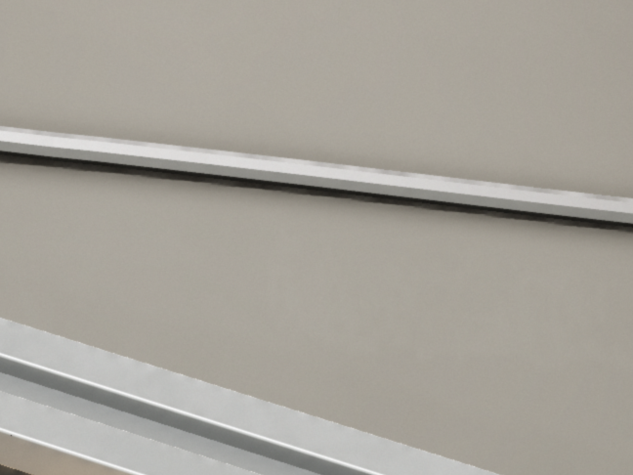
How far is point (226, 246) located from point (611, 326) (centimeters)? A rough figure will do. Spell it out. Nine centimetres.
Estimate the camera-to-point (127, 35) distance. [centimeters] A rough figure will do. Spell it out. Eighty-seven centimetres.
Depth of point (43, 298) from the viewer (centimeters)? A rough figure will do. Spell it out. Eighty centimetres.
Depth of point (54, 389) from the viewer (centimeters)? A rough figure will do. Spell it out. Seventy-five centimetres.
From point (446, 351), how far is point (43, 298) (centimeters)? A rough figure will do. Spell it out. Nine centimetres.
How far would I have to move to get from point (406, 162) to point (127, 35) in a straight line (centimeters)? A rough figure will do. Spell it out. Eight centimetres.
